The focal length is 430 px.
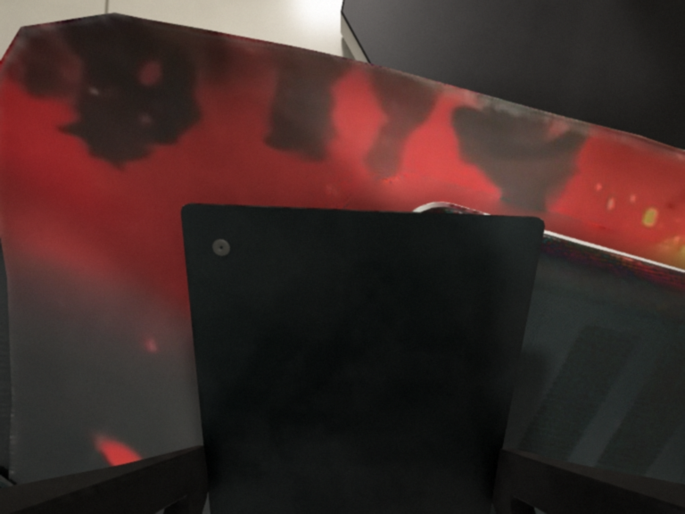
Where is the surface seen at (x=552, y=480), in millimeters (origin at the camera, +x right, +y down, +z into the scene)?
(42, 44, 86)

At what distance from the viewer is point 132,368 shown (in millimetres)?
172

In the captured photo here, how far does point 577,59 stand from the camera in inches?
23.54

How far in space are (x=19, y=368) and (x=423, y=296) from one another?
16.9 centimetres

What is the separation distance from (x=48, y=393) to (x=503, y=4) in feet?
2.134

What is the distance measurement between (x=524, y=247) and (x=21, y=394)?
7.83 inches

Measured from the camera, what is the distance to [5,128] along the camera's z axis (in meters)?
0.138

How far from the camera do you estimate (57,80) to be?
0.428 feet

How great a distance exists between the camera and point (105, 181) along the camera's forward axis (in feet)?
0.478

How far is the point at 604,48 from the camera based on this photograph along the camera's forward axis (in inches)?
23.36

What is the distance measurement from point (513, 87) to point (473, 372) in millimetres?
610

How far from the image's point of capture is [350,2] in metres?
0.571

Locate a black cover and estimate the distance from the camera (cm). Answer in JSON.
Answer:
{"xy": [412, 387], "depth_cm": 10.6}

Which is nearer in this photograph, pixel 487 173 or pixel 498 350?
pixel 498 350

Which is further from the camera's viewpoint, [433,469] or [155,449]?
[155,449]

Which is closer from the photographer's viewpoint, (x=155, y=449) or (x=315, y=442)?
(x=315, y=442)

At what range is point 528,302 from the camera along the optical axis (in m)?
0.098

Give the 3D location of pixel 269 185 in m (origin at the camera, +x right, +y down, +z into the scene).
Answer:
(-0.025, -0.024, 0.147)
